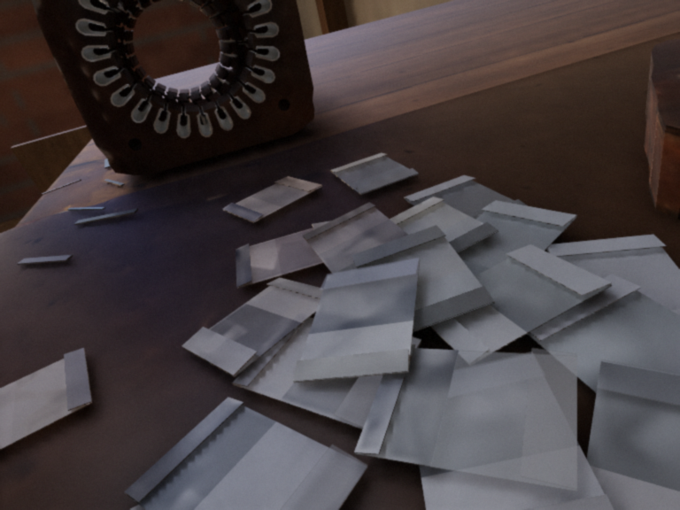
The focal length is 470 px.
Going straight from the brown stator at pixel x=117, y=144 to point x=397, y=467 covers twenty-four centimetres.
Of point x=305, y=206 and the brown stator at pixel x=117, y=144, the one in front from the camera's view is point x=305, y=206.
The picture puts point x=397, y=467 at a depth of eight centimetres.
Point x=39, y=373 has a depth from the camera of thirteen centimetres.
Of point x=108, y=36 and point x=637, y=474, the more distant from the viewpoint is point x=108, y=36.
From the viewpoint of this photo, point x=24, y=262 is nineteen centimetres away.
